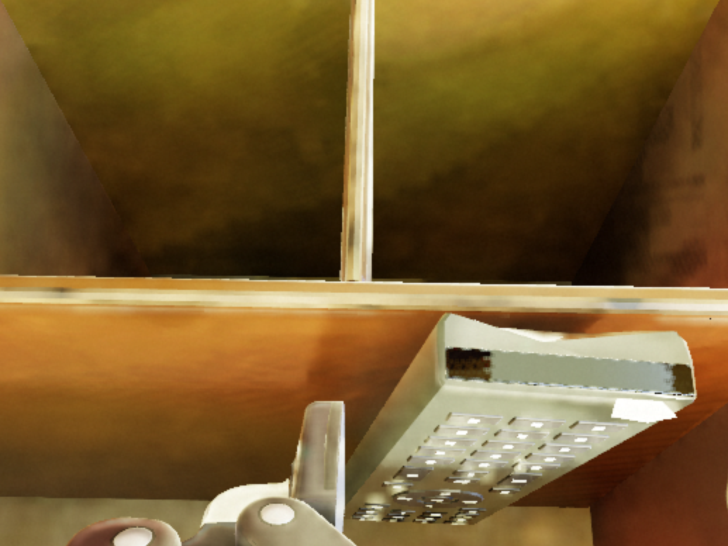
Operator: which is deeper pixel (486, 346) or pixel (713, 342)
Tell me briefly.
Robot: Pixel (713, 342) sits farther back.
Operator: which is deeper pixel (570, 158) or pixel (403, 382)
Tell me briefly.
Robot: Pixel (570, 158) sits farther back.
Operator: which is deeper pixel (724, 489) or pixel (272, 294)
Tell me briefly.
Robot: Pixel (724, 489) sits farther back.
